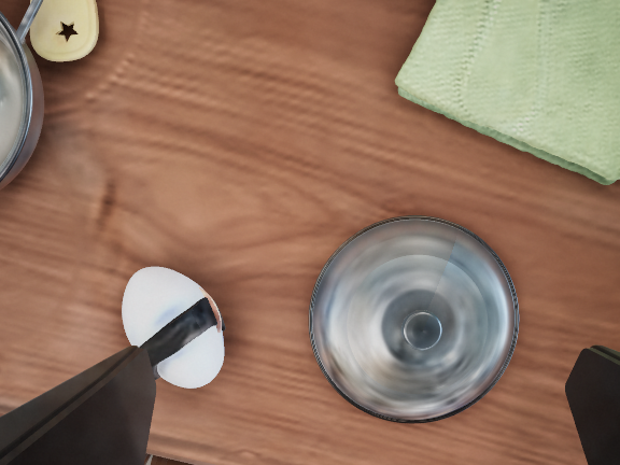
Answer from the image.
Question: Tell me the distance from the viewpoint to the white toy sushi at <161, 293>.
Answer: 271 mm

Question: Say how far point <18, 53> is from the silver pot lid at <450, 305>.
Answer: 200 mm

Question: Depth estimate for the silver pot lid at <450, 305>, please.
Answer: 288 mm

Question: Measure the straight-line distance from point <57, 88> to the white toy sushi at <161, 293>.
Answer: 102 mm

